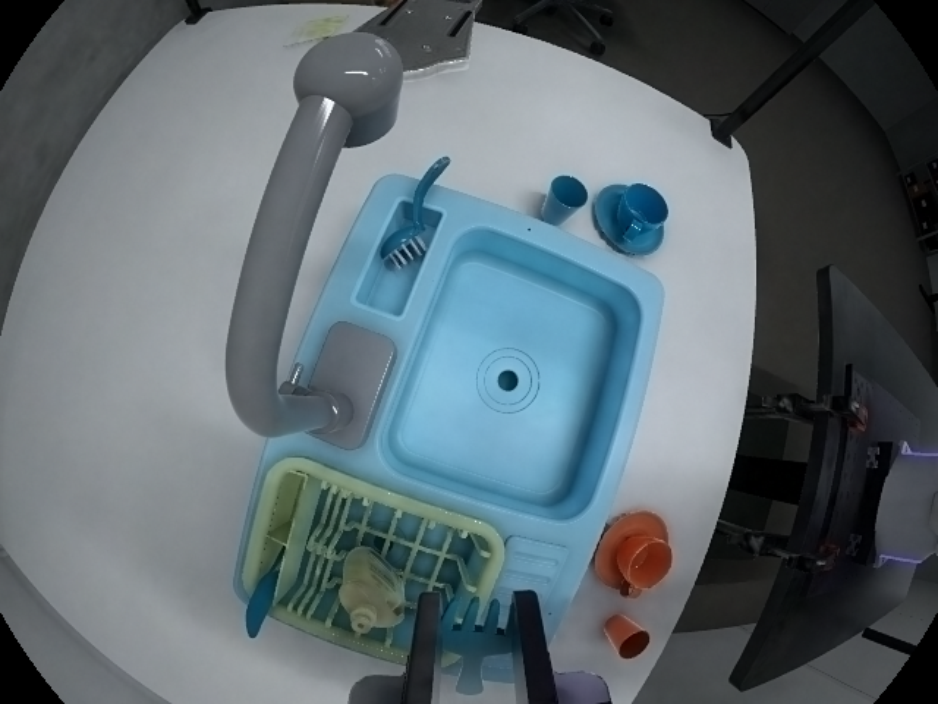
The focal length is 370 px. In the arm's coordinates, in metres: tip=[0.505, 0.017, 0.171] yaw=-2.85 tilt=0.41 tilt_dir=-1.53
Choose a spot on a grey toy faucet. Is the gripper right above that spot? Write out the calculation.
Grey toy faucet: at (336, 84)
Going straight down, the gripper lands at: (444, 474)
Offset right in the picture ≈ -0.041 m
Offset up in the picture ≈ 0.144 m
Picture right, in the arm's axes = (cos(yaw), sin(yaw)) = (cos(-2.85), sin(-2.85)) = (-0.958, -0.287)
Picture up, in the arm's axes = (-sin(yaw), cos(yaw)) = (0.287, -0.958)
Move = offset right * picture right + offset up * picture up = -0.041 * (-0.958, -0.287) + 0.144 * (0.287, -0.958) = (0.081, -0.126) m
New position = tip + move = (0.505, 0.017) + (0.081, -0.126) = (0.586, -0.109) m
Length of the move = sqrt(0.081^2 + (-0.126)^2) = 0.150 m
Lined up (within 0.02 m)? 0.150 >= 0.02, so no
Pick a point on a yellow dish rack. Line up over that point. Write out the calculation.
Yellow dish rack: at (277, 509)
Going straight down, the gripper lands at: (444, 474)
Offset right in the picture ≈ -0.131 m
Offset up in the picture ≈ -0.025 m
Picture right, in the arm's axes = (cos(yaw), sin(yaw)) = (cos(-2.85), sin(-2.85)) = (-0.958, -0.287)
Picture up, in the arm's axes = (-sin(yaw), cos(yaw)) = (0.287, -0.958)
Move = offset right * picture right + offset up * picture up = -0.131 * (-0.958, -0.287) + (-0.025) * (0.287, -0.958) = (0.118, 0.062) m
New position = tip + move = (0.505, 0.017) + (0.118, 0.062) = (0.623, 0.079) m
Length of the move = sqrt(0.118^2 + 0.062^2) = 0.133 m
Lined up before the move (within 0.02 m)? 0.133 >= 0.02, so no
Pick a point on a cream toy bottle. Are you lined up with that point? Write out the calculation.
Cream toy bottle: at (381, 602)
Going straight down, the gripper lands at: (444, 474)
Offset right in the picture ≈ -0.049 m
Offset up in the picture ≈ -0.083 m
Picture right, in the arm's axes = (cos(yaw), sin(yaw)) = (cos(-2.85), sin(-2.85)) = (-0.958, -0.287)
Picture up, in the arm's axes = (-sin(yaw), cos(yaw)) = (0.287, -0.958)
Move = offset right * picture right + offset up * picture up = -0.049 * (-0.958, -0.287) + (-0.083) * (0.287, -0.958) = (0.023, 0.094) m
New position = tip + move = (0.505, 0.017) + (0.023, 0.094) = (0.528, 0.111) m
Length of the move = sqrt(0.023^2 + 0.094^2) = 0.097 m
Lined up (within 0.02 m)? 0.097 >= 0.02, so no
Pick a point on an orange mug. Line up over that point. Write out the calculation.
Orange mug: at (635, 559)
Going straight down, the gripper lands at: (444, 474)
Offset right in the picture ≈ 0.217 m
Offset up in the picture ≈ -0.128 m
Picture right, in the arm's axes = (cos(yaw), sin(yaw)) = (cos(-2.85), sin(-2.85)) = (-0.958, -0.287)
Picture up, in the arm's axes = (-sin(yaw), cos(yaw)) = (0.287, -0.958)
Move = offset right * picture right + offset up * picture up = 0.217 * (-0.958, -0.287) + (-0.128) * (0.287, -0.958) = (-0.245, 0.060) m
New position = tip + move = (0.505, 0.017) + (-0.245, 0.060) = (0.260, 0.077) m
Length of the move = sqrt((-0.245)^2 + 0.060^2) = 0.252 m
Lined up before the move (within 0.02 m)? 0.252 >= 0.02, so no
